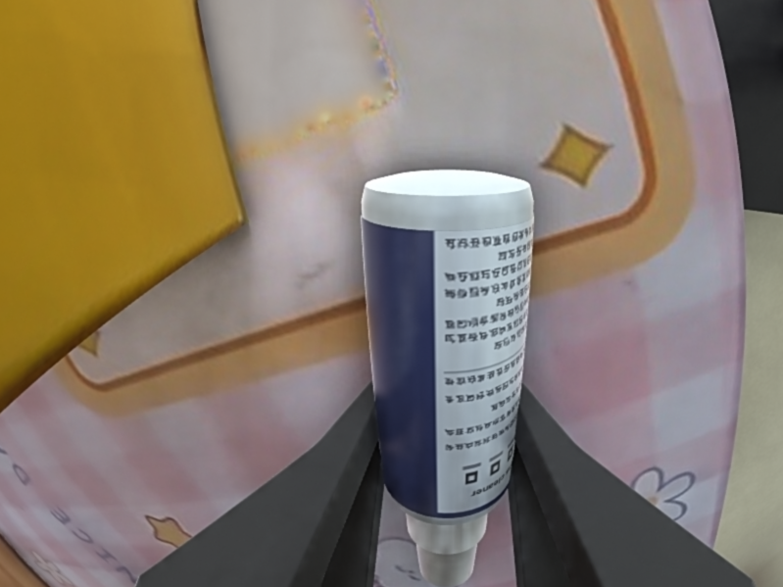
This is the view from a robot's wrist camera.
Determine the physical width of the white blue bottle at (448, 357).
Answer:
The white blue bottle at (448, 357): about 2.9 cm.
How far is the white blue bottle at (448, 357) from me, looking through this camera?
Answer:
I'd say 7.5 cm.
